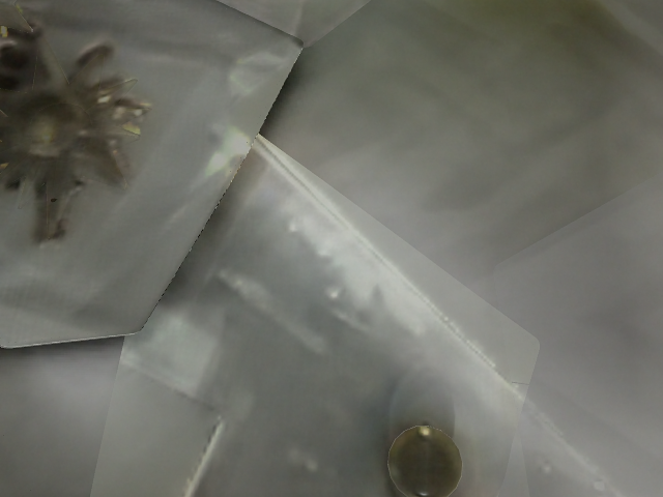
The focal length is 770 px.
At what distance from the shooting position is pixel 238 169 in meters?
0.14
